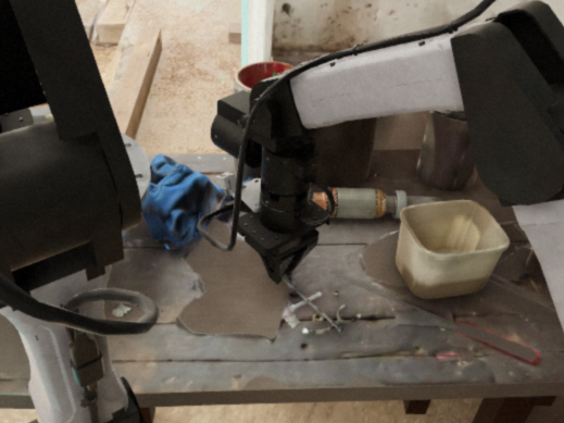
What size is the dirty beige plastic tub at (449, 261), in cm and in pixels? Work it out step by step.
Real span ≈ 13.9 cm
Edges: (396, 254), (509, 242)
Apparent span = sqrt((509 - 396)^2 + (254 - 242)^2) = 114 px
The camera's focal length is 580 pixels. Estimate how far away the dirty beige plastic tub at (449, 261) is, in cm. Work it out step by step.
Depth = focal length * real span / apparent span = 580 * 13.9 / 114 = 70.7 cm
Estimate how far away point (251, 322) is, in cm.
71.8
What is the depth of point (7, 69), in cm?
27.4
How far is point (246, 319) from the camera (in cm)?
72.2
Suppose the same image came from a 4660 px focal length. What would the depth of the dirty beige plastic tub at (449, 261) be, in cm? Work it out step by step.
Depth = focal length * real span / apparent span = 4660 * 13.9 / 114 = 568.2 cm
